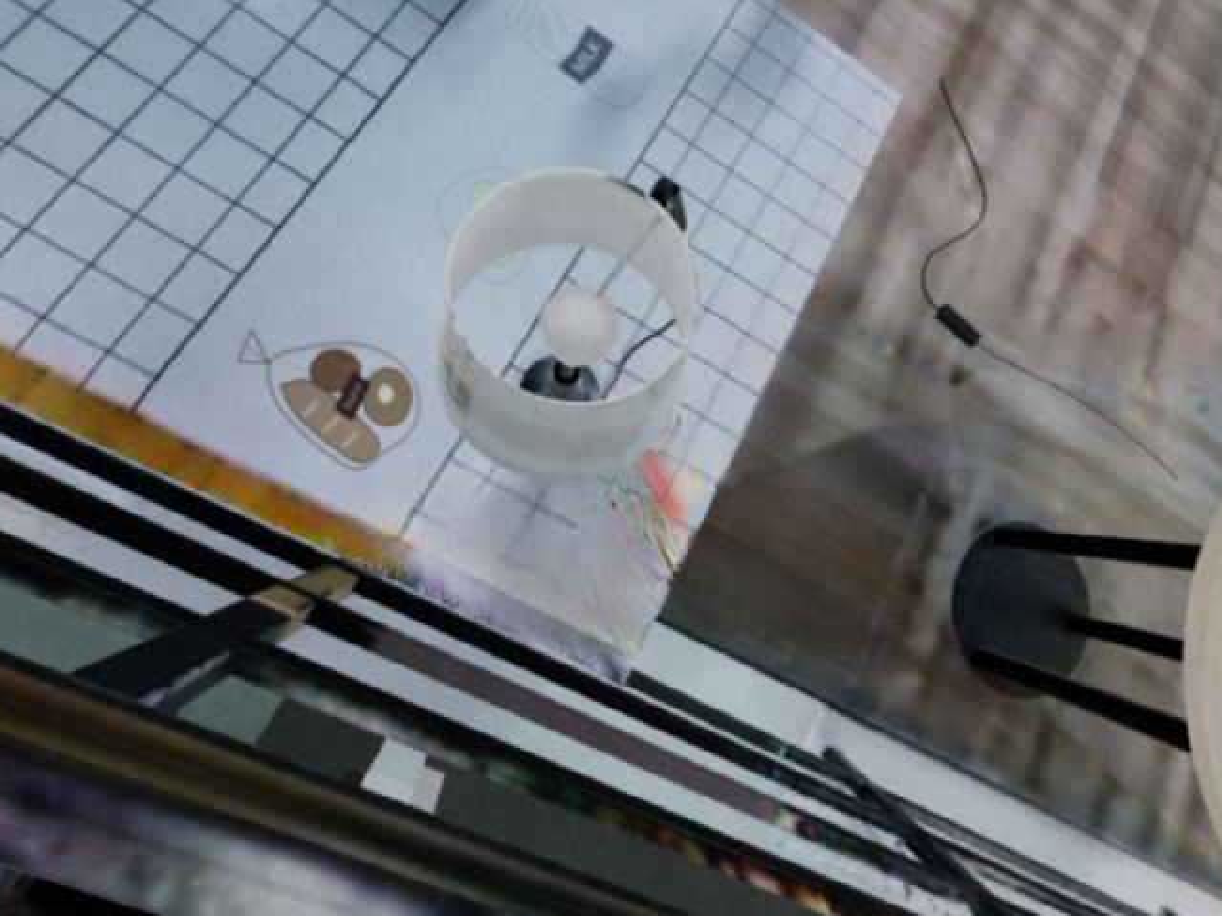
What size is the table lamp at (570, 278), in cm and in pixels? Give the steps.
Real span ≈ 23.2 cm
Edges: (551, 481), (581, 168)
Span in the image = √((581 − 551)² + (481 − 168)²) = 314 px
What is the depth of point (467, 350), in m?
0.274
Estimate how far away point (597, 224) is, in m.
0.396
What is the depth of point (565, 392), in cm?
54.9
